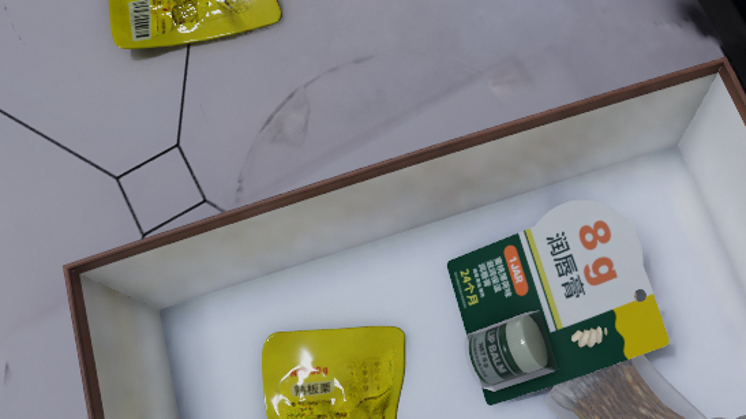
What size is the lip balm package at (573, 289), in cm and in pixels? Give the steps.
True size ≈ 11.0 cm
Endpoints: (463, 326), (643, 266)
Apparent size = √((643 - 463)² + (326 - 266)²) = 190 px
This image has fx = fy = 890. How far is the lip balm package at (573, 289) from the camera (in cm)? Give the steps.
Depth = focal length · true size / apparent size = 890 · 11.0 / 190 = 51.5 cm
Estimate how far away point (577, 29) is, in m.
0.586
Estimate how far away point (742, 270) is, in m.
0.503
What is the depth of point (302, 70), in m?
0.595
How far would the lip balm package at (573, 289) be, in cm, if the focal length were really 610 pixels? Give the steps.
Depth = focal length · true size / apparent size = 610 · 11.0 / 190 = 35.3 cm
